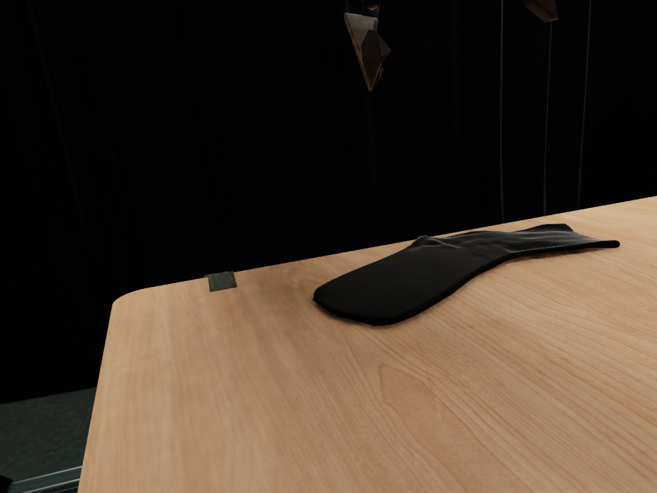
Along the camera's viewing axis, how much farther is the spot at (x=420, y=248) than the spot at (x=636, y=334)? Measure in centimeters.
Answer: Roughly 15.8 cm.
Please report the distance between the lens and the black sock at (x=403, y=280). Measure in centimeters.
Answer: Roughly 36.2 cm.
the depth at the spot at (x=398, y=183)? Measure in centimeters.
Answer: Roughly 142.1 cm.
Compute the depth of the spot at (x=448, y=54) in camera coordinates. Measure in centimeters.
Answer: Roughly 132.9 cm.
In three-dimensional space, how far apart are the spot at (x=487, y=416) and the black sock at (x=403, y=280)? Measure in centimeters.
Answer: Roughly 15.3 cm.
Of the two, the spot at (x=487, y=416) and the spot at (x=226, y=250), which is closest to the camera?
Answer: The spot at (x=487, y=416).
